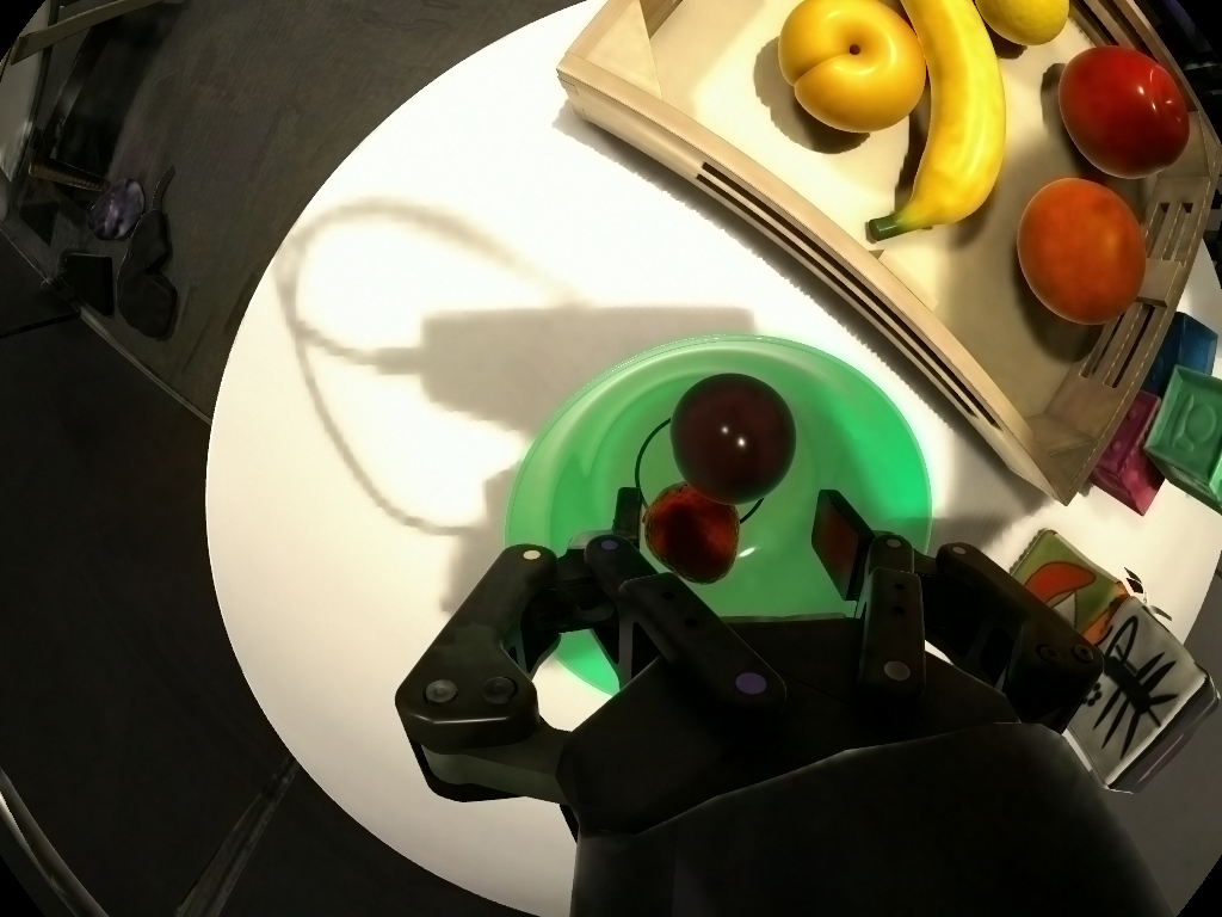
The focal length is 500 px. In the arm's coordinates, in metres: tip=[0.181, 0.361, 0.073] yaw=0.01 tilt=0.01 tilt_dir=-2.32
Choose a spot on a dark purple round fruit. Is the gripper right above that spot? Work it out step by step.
Dark purple round fruit: pixel (736, 431)
Where the gripper would land: (721, 490)
Error right in the picture ~ 0.003 m
Error up in the picture ~ 0.024 m
Picture right, in the arm's axes = (cos(yaw), sin(yaw)) = (cos(0.01), sin(0.01)) = (1.000, 0.010)
Picture up, in the arm's axes = (-sin(yaw), cos(yaw)) = (-0.010, 1.000)
Move = error right * picture right + error up * picture up = 0.003 * (1.000, 0.010) + 0.024 * (-0.010, 1.000) = (0.003, 0.024) m
Goal = tip + move = (0.181, 0.361) + (0.003, 0.024) = (0.184, 0.385) m
Distance to move = sqrt(0.003**2 + 0.024**2) = 0.024 m
Lined up (within 0.02 m)? 0.024 >= 0.02, so no
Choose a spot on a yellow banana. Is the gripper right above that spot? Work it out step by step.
Yellow banana: pixel (956, 180)
Where the gripper would land: (721, 490)
Error right in the picture ~ 0.099 m
Error up in the picture ~ 0.131 m
Picture right, in the arm's axes = (cos(yaw), sin(yaw)) = (cos(0.01), sin(0.01)) = (1.000, 0.010)
Picture up, in the arm's axes = (-sin(yaw), cos(yaw)) = (-0.010, 1.000)
Move = error right * picture right + error up * picture up = 0.099 * (1.000, 0.010) + 0.131 * (-0.010, 1.000) = (0.098, 0.132) m
Goal = tip + move = (0.181, 0.361) + (0.098, 0.132) = (0.279, 0.493) m
Distance to move = sqrt(0.098**2 + 0.132**2) = 0.164 m
Lined up (within 0.02 m)? 0.164 >= 0.02, so no
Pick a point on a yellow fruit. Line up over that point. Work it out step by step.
Yellow fruit: pixel (882, 78)
Where the gripper would land: (721, 490)
Error right in the picture ~ 0.055 m
Error up in the picture ~ 0.158 m
Picture right, in the arm's axes = (cos(yaw), sin(yaw)) = (cos(0.01), sin(0.01)) = (1.000, 0.010)
Picture up, in the arm's axes = (-sin(yaw), cos(yaw)) = (-0.010, 1.000)
Move = error right * picture right + error up * picture up = 0.055 * (1.000, 0.010) + 0.158 * (-0.010, 1.000) = (0.053, 0.159) m
Goal = tip + move = (0.181, 0.361) + (0.053, 0.159) = (0.234, 0.520) m
Distance to move = sqrt(0.053**2 + 0.159**2) = 0.168 m
Lined up to begin with (within 0.02 m)? 0.168 >= 0.02, so no
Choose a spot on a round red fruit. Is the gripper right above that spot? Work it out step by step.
Round red fruit: pixel (1085, 148)
Where the gripper would land: (721, 490)
Error right in the picture ~ 0.206 m
Error up in the picture ~ 0.180 m
Picture right, in the arm's axes = (cos(yaw), sin(yaw)) = (cos(0.01), sin(0.01)) = (1.000, 0.010)
Picture up, in the arm's axes = (-sin(yaw), cos(yaw)) = (-0.010, 1.000)
Move = error right * picture right + error up * picture up = 0.206 * (1.000, 0.010) + 0.180 * (-0.010, 1.000) = (0.204, 0.182) m
Goal = tip + move = (0.181, 0.361) + (0.204, 0.182) = (0.385, 0.543) m
Distance to move = sqrt(0.204**2 + 0.182**2) = 0.273 m
Lined up (within 0.02 m)? 0.273 >= 0.02, so no
